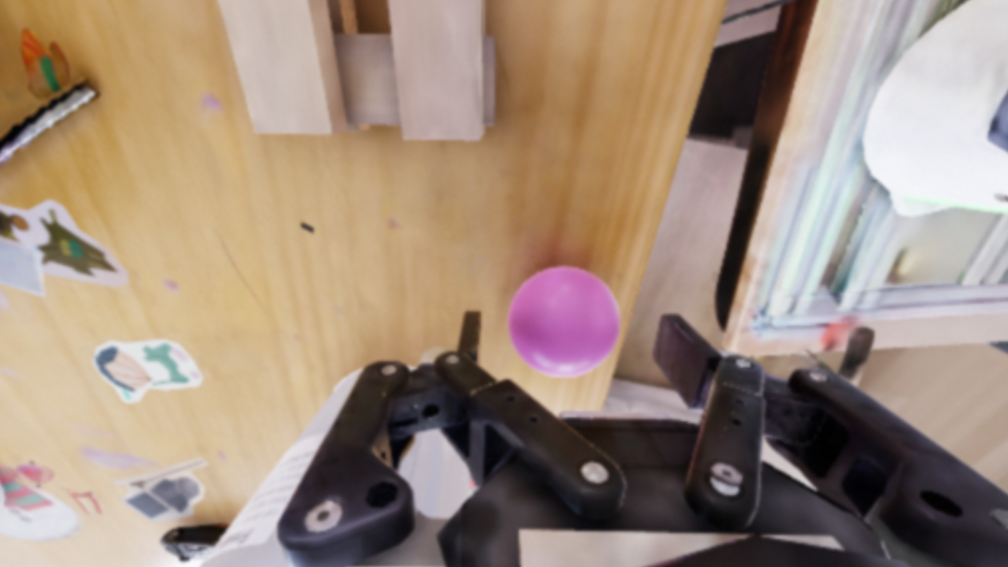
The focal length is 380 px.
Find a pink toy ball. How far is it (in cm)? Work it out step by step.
Position in the image: (543, 326)
Edge pixels: (506, 322), (620, 322)
Span in pixels = 620 - 506 = 114 px
Physical span ≈ 4.7 cm
Depth = focal length * physical span / span in pixels = 380 * 4.7 / 114 = 15.7 cm
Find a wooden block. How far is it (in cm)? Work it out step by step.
Position in the image: (426, 10)
Edge pixels: (393, 38), (480, 37)
Span in pixels = sqrt((480 - 393)^2 + (38 - 37)^2) = 87 px
Physical span ≈ 2.4 cm
Depth = focal length * physical span / span in pixels = 380 * 2.4 / 87 = 10.5 cm
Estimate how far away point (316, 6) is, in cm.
10.5
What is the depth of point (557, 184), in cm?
16.4
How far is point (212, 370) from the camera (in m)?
0.220
